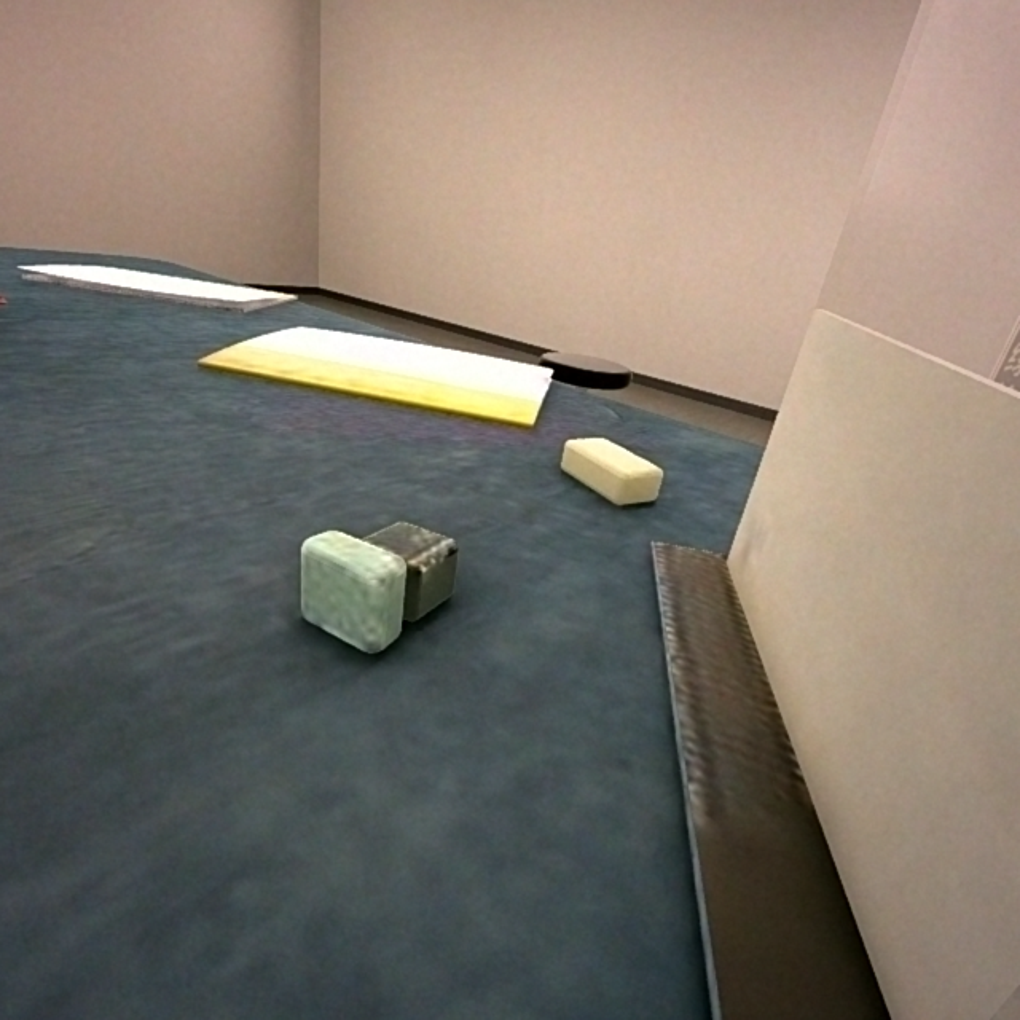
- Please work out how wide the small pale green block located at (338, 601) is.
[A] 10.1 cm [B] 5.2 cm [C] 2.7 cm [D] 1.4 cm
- C
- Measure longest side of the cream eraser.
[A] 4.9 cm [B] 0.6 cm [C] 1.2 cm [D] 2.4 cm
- A
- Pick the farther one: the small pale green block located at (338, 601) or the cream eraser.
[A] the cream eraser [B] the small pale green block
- A
